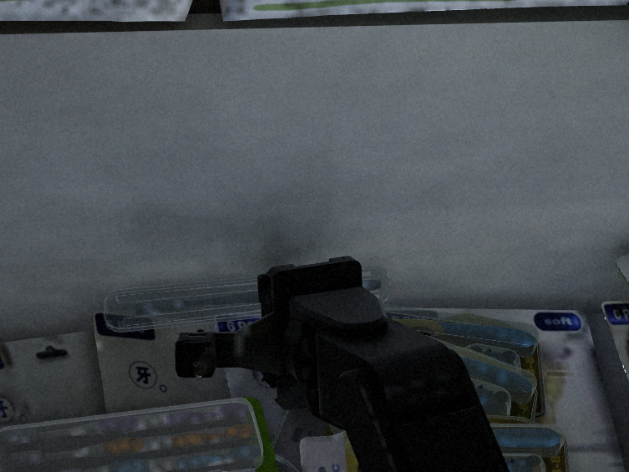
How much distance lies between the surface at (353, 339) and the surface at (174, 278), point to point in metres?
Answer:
The distance is about 0.23 m.
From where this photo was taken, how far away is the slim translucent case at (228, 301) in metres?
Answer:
Approximately 1.65 m.
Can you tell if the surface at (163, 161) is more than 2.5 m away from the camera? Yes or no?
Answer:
No.
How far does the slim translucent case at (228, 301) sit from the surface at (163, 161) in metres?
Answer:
Estimated: 0.18 m.
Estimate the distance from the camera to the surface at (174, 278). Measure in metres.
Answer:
That's 1.66 m.
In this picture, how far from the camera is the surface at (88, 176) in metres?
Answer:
Around 1.50 m.
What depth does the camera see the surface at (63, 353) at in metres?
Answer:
The camera is 1.65 m from the surface at (63, 353).
